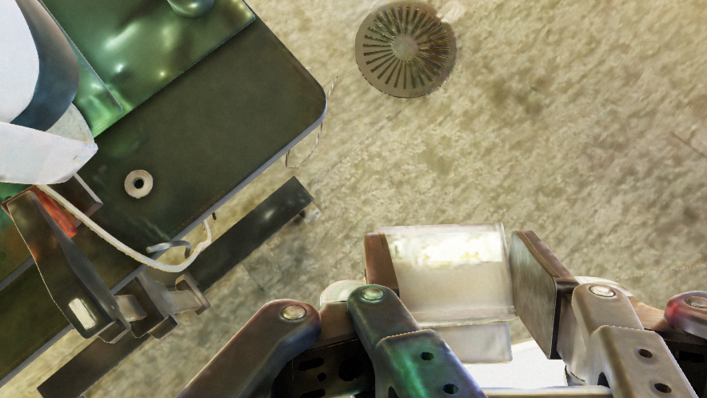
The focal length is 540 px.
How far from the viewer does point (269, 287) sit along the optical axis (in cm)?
107.2

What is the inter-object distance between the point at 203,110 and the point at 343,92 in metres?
0.786

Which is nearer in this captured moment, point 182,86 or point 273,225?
point 182,86

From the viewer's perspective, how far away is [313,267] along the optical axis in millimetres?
1080

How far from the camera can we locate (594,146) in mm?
1130

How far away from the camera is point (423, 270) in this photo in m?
0.168

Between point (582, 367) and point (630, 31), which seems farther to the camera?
point (630, 31)

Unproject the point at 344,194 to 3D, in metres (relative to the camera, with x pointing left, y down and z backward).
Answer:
(0.019, -0.008, -1.103)

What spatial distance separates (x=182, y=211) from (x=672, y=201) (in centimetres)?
107.1

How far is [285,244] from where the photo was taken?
1.085 metres

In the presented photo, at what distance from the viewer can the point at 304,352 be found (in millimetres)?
113

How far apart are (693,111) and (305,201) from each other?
826 mm

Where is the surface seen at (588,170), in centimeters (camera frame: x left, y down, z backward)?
(-47.8, -5.7, -112.2)

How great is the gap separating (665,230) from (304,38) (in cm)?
83.6

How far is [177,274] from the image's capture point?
930mm

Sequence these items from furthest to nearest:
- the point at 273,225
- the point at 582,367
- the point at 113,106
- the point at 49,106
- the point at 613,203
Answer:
1. the point at 613,203
2. the point at 273,225
3. the point at 113,106
4. the point at 49,106
5. the point at 582,367

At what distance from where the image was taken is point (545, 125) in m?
1.134
